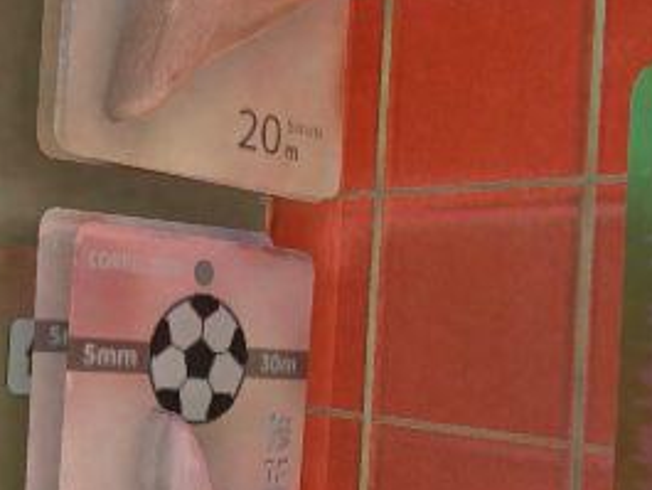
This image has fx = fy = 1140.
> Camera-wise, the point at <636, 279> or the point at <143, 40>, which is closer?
The point at <636, 279>.
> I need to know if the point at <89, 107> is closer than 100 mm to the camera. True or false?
False.
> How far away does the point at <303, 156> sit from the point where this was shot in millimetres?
311 mm.
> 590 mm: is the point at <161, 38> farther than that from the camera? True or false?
False.
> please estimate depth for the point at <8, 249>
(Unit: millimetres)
277 mm.
